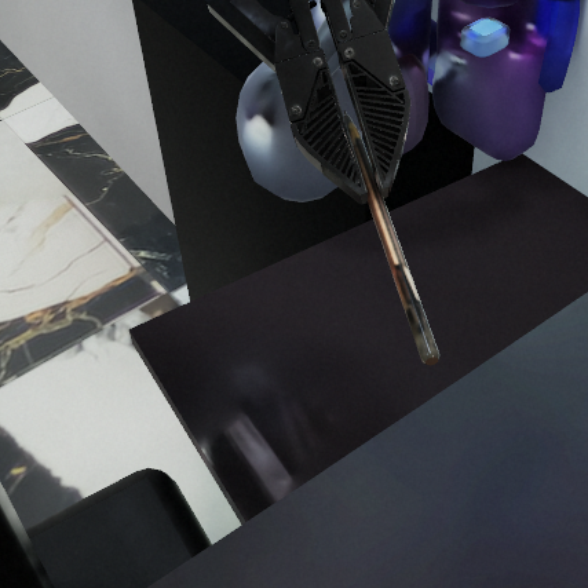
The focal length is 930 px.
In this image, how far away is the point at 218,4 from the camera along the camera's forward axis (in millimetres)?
445

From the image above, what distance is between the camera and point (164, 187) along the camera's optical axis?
6.605 feet

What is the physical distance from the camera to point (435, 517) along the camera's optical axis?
0.307 meters

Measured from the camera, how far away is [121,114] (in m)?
2.026

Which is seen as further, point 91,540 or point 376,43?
point 91,540

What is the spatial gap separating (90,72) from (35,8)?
0.931 ft

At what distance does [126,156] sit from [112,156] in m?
0.110

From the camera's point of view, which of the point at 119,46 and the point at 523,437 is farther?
the point at 119,46

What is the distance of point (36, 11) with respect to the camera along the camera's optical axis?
2209mm

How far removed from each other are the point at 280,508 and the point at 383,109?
0.658 ft

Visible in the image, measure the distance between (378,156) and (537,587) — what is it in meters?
0.210

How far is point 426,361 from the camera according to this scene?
1.241 feet

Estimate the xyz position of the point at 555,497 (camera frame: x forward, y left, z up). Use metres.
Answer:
(0.309, -0.086, -0.067)

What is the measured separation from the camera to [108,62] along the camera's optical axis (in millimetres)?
1937

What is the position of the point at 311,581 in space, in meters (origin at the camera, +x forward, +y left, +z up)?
(0.294, -0.006, -0.089)

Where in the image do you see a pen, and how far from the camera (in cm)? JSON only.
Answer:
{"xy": [387, 226], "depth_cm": 42.7}

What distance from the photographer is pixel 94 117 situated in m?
2.216

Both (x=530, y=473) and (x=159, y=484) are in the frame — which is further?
(x=159, y=484)
